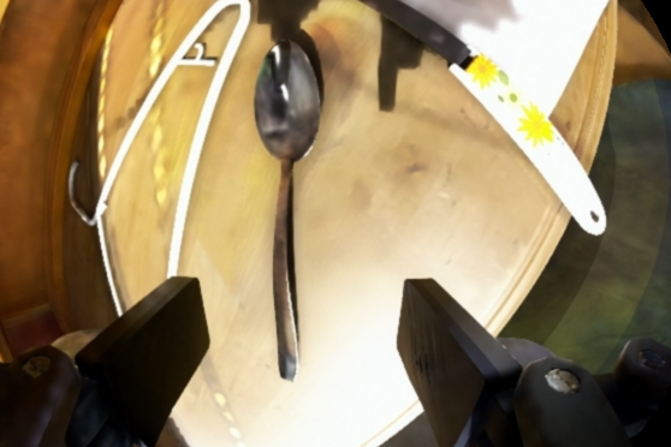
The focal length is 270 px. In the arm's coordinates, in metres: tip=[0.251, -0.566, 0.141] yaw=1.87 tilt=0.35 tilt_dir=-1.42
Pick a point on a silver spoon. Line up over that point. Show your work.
Silver spoon: at (284, 137)
Spot straight below the gripper: (358, 245)
Gap right in the image ~ -0.041 m
Gap up in the image ~ 0.058 m
Image right, in the arm's axes = (cos(yaw), sin(yaw)) = (cos(1.87), sin(1.87)) = (-0.295, 0.956)
Image up, in the arm's axes = (-sin(yaw), cos(yaw)) = (-0.956, -0.295)
Move = gap right * image right + gap up * image up = -0.041 * (-0.295, 0.956) + 0.058 * (-0.956, -0.295) = (-0.043, -0.056) m
Goal = tip + move = (0.251, -0.566) + (-0.043, -0.056) = (0.208, -0.622) m
Length of the move = sqrt((-0.043)**2 + (-0.056)**2) = 0.071 m
Lined up before the move (within 0.02 m)? 0.071 >= 0.02, so no
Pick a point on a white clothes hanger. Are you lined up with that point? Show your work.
White clothes hanger: at (148, 103)
Spot straight below the gripper: (358, 245)
Gap right in the image ~ -0.166 m
Gap up in the image ~ 0.103 m
Image right, in the arm's axes = (cos(yaw), sin(yaw)) = (cos(1.87), sin(1.87)) = (-0.295, 0.956)
Image up, in the arm's axes = (-sin(yaw), cos(yaw)) = (-0.956, -0.295)
Move = gap right * image right + gap up * image up = -0.166 * (-0.295, 0.956) + 0.103 * (-0.956, -0.295) = (-0.049, -0.189) m
Goal = tip + move = (0.251, -0.566) + (-0.049, -0.189) = (0.202, -0.755) m
Length of the move = sqrt((-0.049)**2 + (-0.189)**2) = 0.195 m
Lined up (within 0.02 m)? 0.195 >= 0.02, so no
